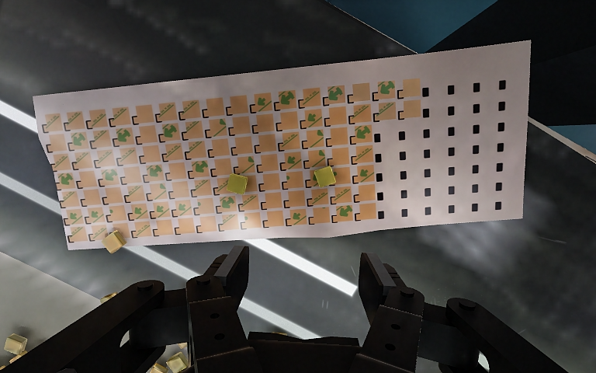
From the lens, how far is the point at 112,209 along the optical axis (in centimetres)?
19.6

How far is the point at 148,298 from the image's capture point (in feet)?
0.32

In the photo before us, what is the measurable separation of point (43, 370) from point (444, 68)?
0.21m

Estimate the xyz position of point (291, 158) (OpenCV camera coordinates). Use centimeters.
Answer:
(-0.4, -1.7, 18.6)

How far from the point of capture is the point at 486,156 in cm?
18.2

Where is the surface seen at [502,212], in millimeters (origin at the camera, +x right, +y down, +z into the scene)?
(127, 16, 187)

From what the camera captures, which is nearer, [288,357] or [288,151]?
[288,357]

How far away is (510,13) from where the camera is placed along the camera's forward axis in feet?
1.30

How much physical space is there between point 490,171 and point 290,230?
0.419ft

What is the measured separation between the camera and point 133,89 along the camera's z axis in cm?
18.2

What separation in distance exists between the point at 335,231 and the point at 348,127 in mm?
66

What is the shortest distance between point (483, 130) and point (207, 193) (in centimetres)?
17.2

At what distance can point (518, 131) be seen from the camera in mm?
179

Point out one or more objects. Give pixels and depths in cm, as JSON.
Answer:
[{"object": "tan block", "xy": [177, 365], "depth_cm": 21.1}, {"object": "sticker sheet", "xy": [445, 153], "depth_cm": 18.2}, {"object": "plain yellow block", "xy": [322, 173], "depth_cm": 18.2}]

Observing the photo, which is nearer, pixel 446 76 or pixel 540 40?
pixel 446 76

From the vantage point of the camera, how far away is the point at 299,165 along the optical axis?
187mm

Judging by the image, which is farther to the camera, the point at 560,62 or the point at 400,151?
the point at 560,62

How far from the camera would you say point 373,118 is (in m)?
0.18
